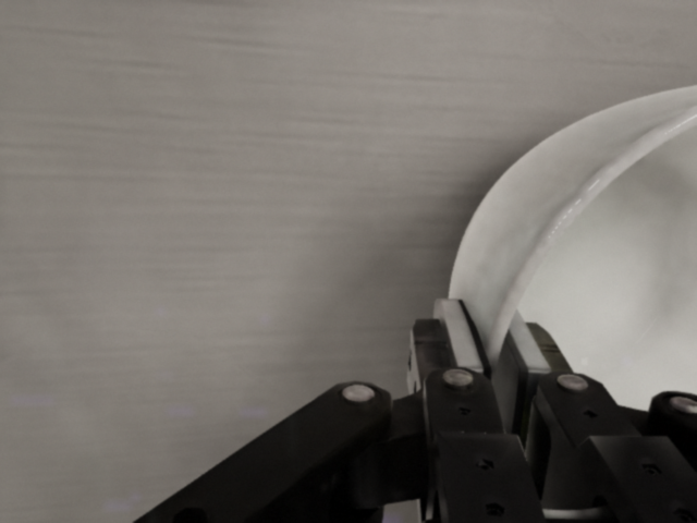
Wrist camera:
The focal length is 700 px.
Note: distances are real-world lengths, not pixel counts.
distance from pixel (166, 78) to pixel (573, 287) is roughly 5.5 inches
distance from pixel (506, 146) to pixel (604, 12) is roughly 1.8 inches
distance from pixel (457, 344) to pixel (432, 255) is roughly 3.1 inches
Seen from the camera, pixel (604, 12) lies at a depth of 8.0 inches.
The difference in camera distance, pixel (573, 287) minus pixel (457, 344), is 3.3 inches.
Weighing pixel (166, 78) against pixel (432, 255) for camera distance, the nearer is pixel (166, 78).
